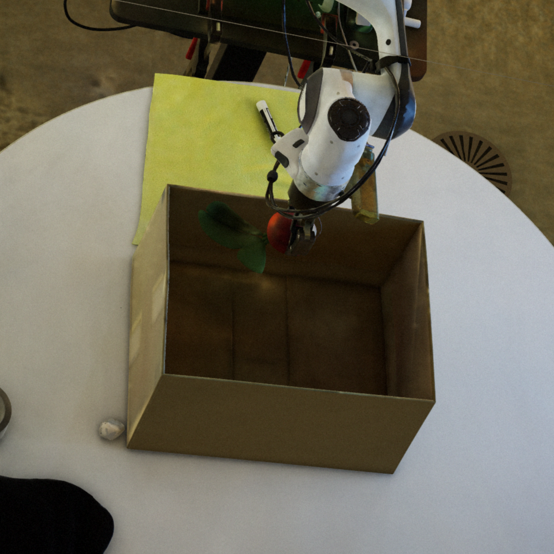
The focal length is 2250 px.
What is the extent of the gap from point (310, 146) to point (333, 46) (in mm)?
770

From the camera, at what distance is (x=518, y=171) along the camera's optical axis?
5.20 metres

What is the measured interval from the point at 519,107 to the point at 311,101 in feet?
6.08

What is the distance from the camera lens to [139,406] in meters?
3.75

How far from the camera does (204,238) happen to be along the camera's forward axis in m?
3.91

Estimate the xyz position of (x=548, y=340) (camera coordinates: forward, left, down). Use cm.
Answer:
(414.9, -50.0, 11.7)

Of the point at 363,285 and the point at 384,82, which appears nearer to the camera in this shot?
the point at 384,82

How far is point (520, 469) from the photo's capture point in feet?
13.15

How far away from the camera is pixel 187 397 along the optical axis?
366.7 cm

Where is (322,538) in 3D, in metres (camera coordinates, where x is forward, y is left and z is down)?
(3.843, -0.077, 0.447)

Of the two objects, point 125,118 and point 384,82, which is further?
point 125,118

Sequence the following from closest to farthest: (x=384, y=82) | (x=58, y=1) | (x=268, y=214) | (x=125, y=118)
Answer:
1. (x=384, y=82)
2. (x=268, y=214)
3. (x=125, y=118)
4. (x=58, y=1)

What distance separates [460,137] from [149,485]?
5.520 feet

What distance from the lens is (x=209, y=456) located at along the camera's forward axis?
385.1 centimetres

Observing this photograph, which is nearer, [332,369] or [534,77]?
[332,369]

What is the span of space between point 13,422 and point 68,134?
1.914ft

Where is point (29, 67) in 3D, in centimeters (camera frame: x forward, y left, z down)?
(497.7, 54.7, -46.4)

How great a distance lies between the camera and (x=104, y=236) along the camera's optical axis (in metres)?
4.00

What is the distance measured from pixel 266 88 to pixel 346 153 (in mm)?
792

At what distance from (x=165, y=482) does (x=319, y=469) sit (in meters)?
0.28

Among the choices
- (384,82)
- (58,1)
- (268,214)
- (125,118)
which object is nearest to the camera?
(384,82)

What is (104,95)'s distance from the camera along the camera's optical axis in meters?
5.00

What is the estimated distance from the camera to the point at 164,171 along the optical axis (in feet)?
13.41
